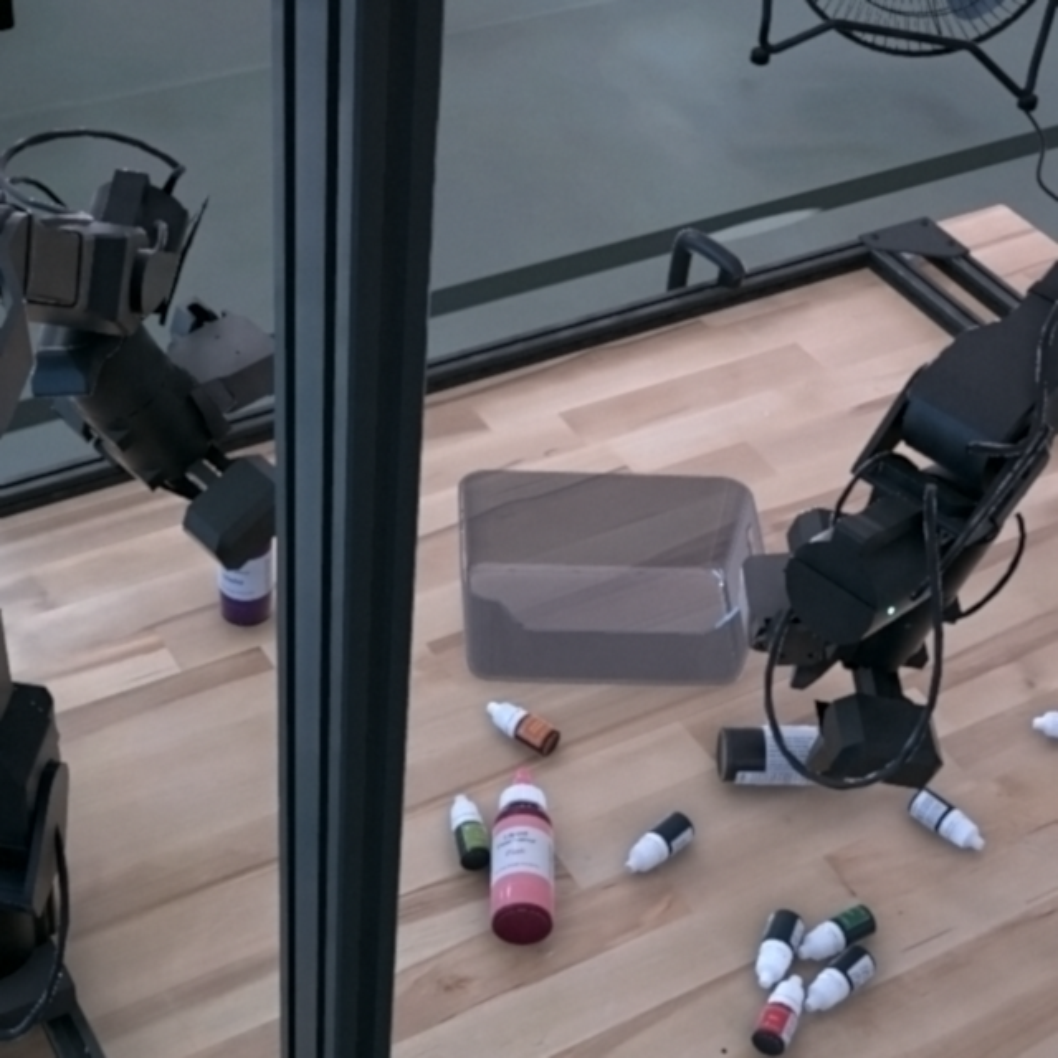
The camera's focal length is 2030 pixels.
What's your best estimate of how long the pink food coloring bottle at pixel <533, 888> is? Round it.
Around 8 cm.

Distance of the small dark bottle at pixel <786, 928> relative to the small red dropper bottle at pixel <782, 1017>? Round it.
Around 6 cm.

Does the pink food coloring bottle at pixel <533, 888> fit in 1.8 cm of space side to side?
No.

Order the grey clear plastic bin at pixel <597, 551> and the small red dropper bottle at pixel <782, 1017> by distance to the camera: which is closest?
The small red dropper bottle.

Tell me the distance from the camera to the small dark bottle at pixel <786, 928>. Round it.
Around 114 cm.

